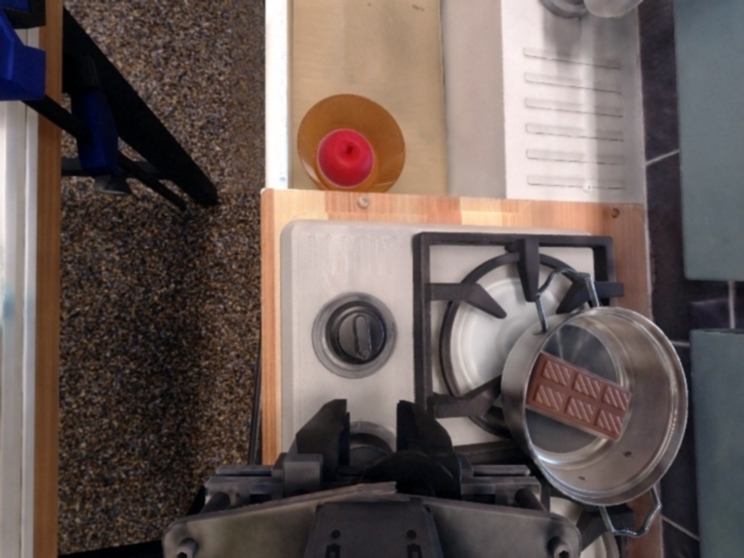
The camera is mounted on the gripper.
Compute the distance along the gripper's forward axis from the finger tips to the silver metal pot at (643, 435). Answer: About 44 mm, forward only.
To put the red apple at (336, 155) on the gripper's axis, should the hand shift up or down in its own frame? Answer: It's up in the gripper's frame.
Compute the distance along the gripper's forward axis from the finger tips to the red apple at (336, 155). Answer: About 111 mm, forward only.
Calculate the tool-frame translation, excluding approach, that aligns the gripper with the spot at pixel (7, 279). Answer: Move the gripper 171 mm left and 64 mm up.
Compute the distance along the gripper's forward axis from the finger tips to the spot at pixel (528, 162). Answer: About 90 mm, forward only.
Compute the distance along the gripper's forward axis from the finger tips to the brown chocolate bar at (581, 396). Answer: About 40 mm, forward only.
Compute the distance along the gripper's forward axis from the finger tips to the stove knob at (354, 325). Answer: About 28 mm, forward only.
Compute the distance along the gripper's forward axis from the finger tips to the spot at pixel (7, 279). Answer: About 12 mm, forward only.
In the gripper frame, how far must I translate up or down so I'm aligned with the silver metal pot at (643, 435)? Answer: Go 24 mm down.
